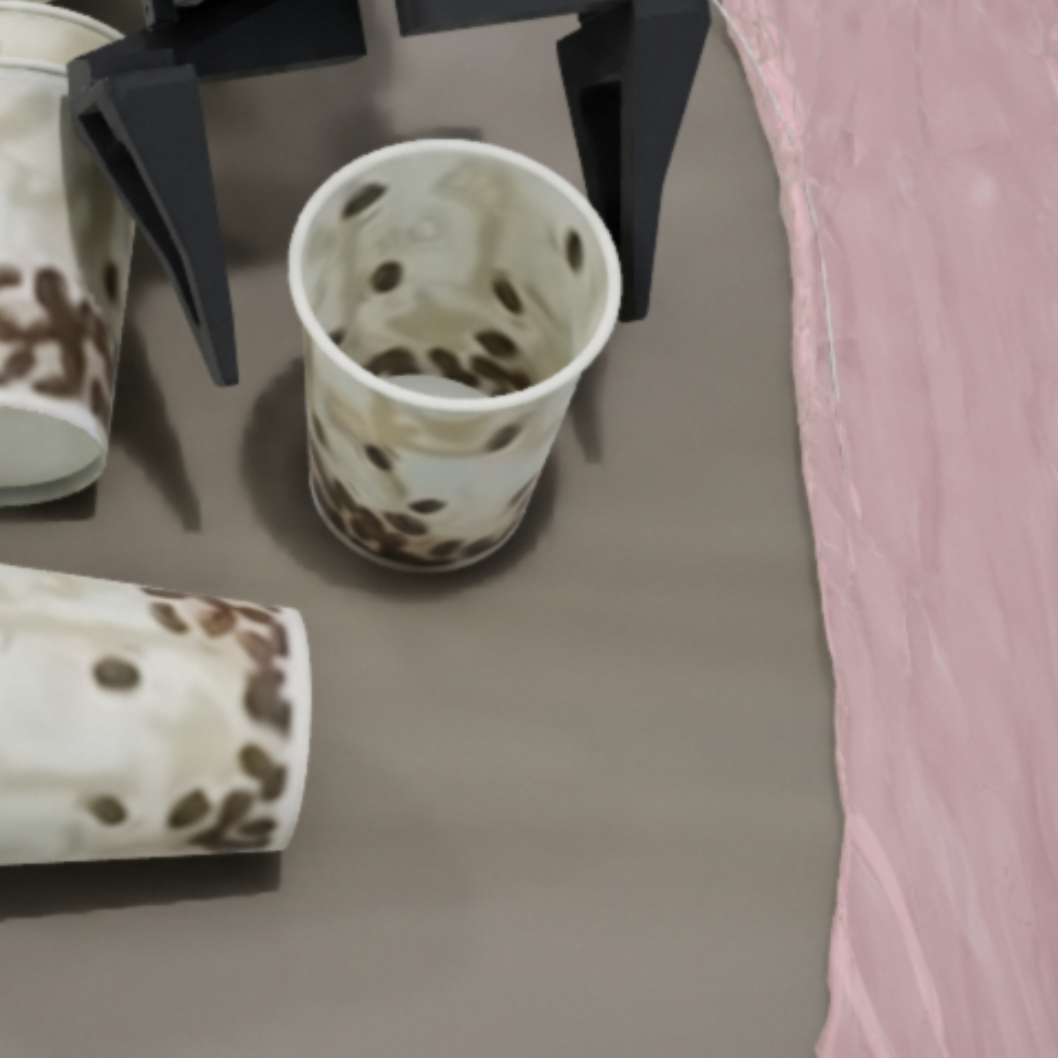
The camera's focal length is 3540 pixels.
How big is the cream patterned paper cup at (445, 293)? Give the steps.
True size ≈ 10.8 cm
Opposite edges: (331, 531), (514, 152)
Size in the image = √((514 - 331)² + (531 - 152)²) = 421 px
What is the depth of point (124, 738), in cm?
78.7
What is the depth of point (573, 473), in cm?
91.0
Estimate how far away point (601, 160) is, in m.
0.87
